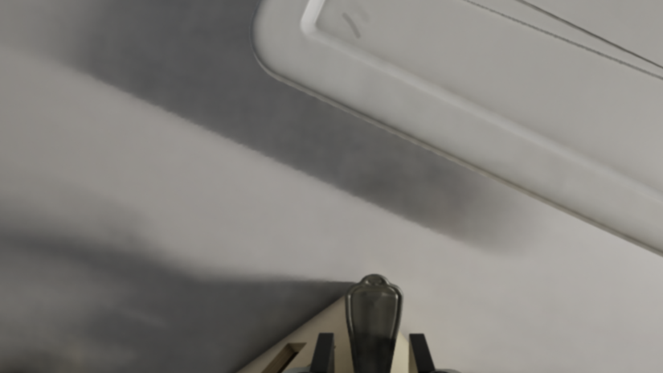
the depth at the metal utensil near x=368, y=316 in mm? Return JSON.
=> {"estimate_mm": 187}
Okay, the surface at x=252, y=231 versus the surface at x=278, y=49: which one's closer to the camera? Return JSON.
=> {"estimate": "surface at x=278, y=49"}
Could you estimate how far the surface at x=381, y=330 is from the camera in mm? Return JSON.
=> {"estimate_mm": 189}
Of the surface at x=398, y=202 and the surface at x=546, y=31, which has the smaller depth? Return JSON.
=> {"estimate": "surface at x=546, y=31"}
